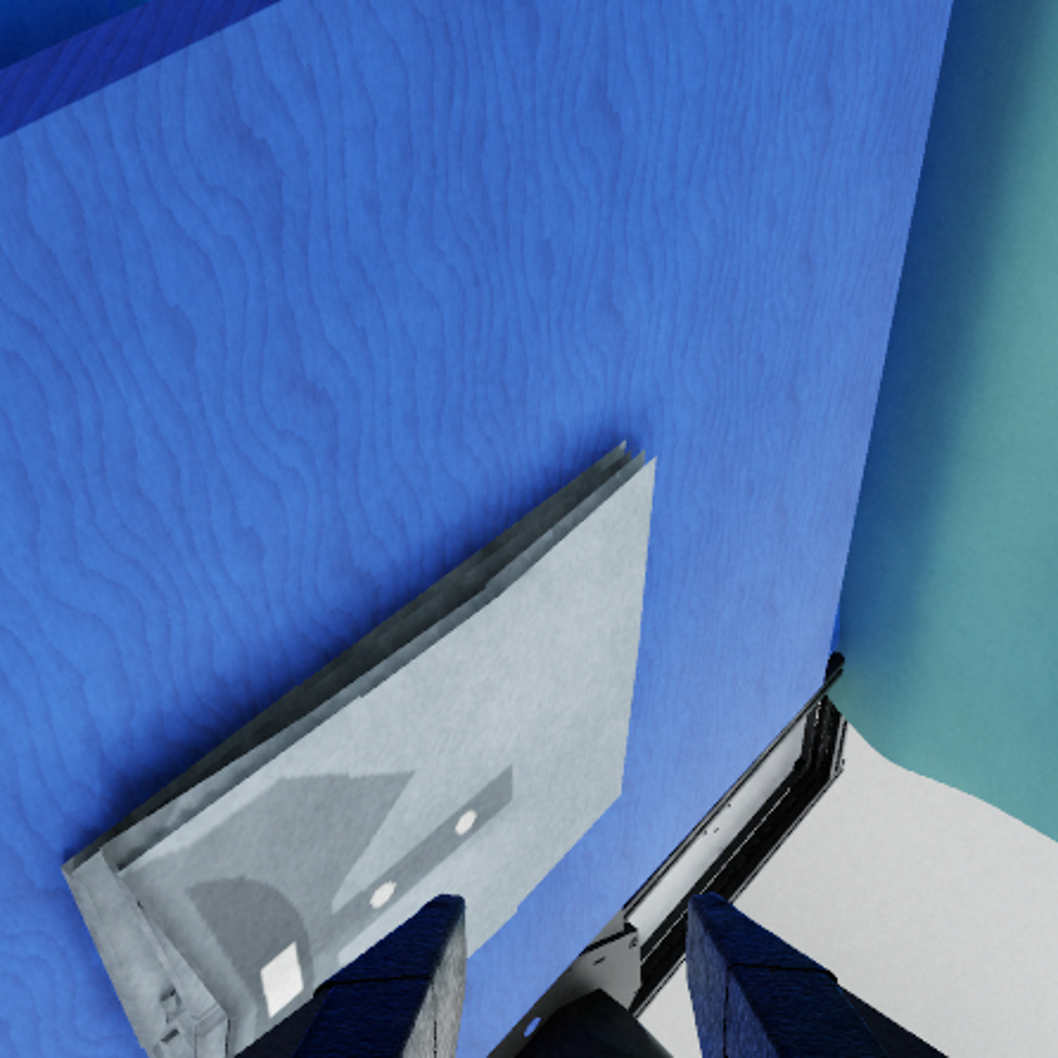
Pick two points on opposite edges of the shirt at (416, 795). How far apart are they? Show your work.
Actual size: about 20.4 cm
Edge pixels: (125, 1013), (640, 629)
Size in pixels = sqrt((640 - 125)^2 + (1013 - 629)^2) = 642 px
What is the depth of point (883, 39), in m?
0.434
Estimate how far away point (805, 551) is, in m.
0.614
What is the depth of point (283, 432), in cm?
30.3
